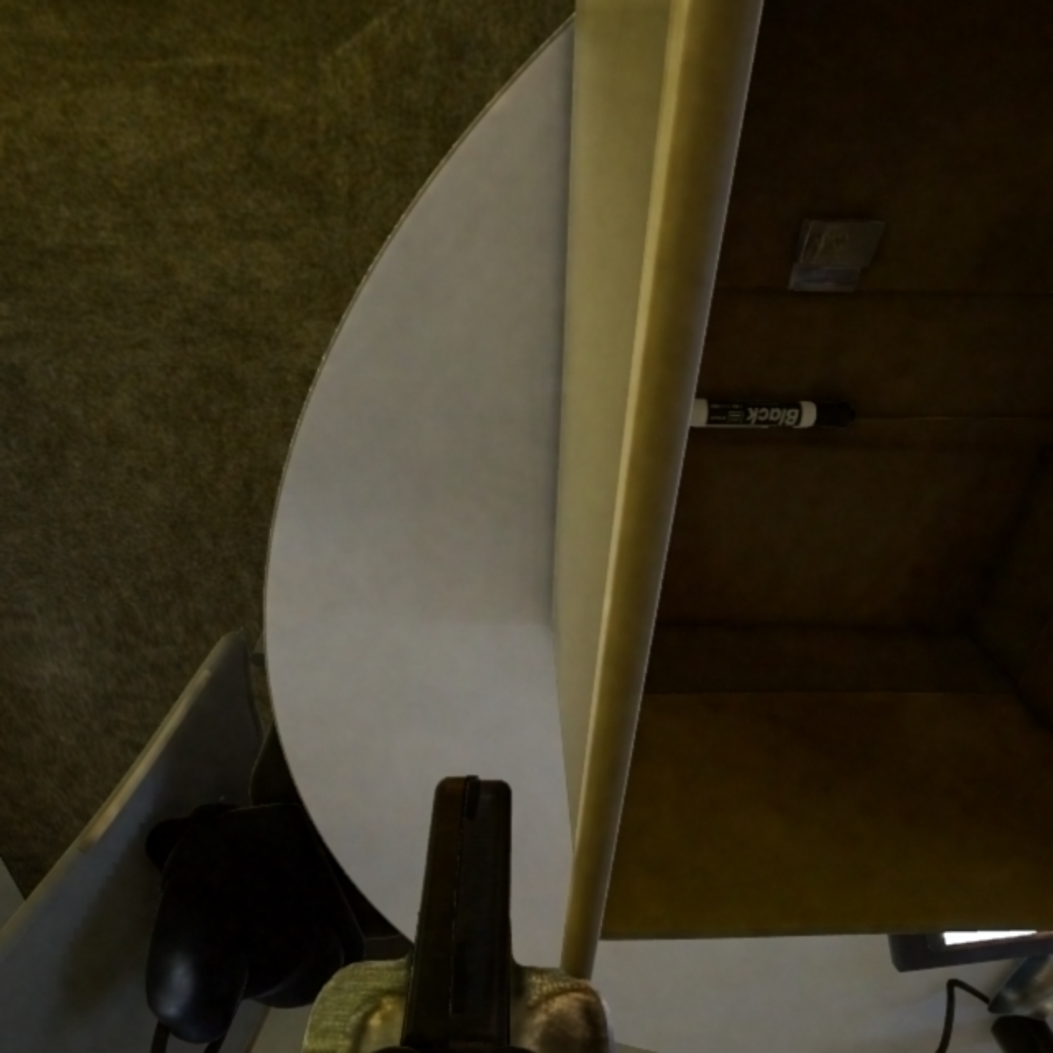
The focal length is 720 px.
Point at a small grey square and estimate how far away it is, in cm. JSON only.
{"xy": [828, 262], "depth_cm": 43.7}
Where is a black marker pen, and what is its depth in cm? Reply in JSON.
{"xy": [787, 413], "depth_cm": 48.2}
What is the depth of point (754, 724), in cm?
49.6
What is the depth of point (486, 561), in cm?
56.8
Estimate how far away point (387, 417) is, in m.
0.505
